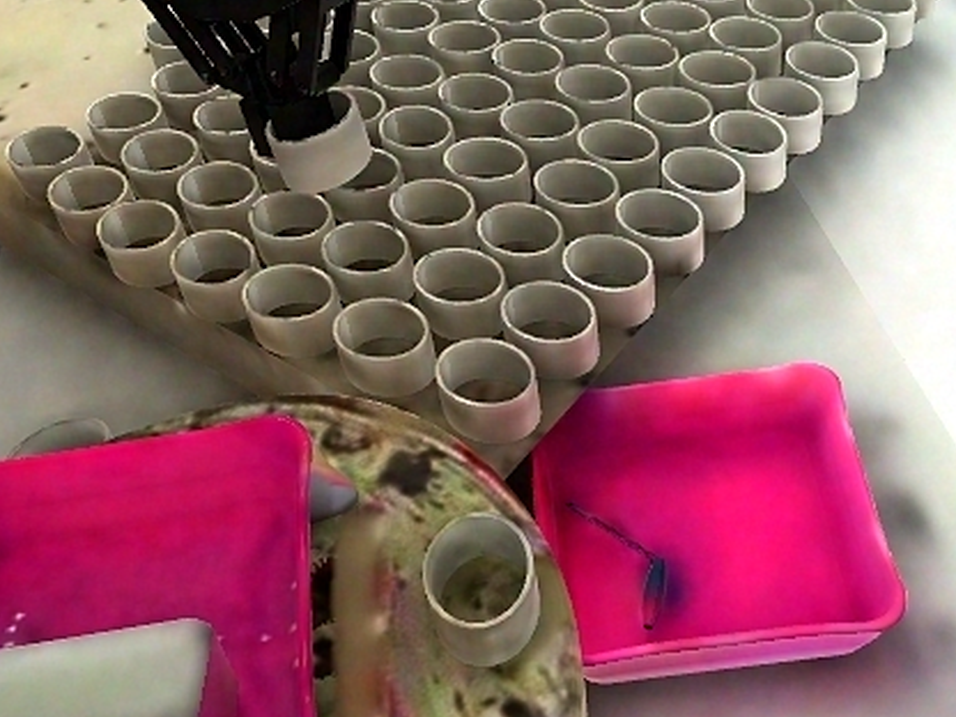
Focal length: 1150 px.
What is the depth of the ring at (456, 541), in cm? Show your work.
Physical span ≈ 3.8 cm
Opposite edges: (467, 515), (497, 664)
Apparent span = sqrt((497 - 467)^2 + (664 - 515)^2) = 152 px
Distance from the camera = focal length * physical span / apparent span = 1150 * 3.8 / 152 = 28.8 cm
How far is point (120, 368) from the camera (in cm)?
44.0
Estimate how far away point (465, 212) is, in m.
0.441
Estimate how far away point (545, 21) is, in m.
0.529
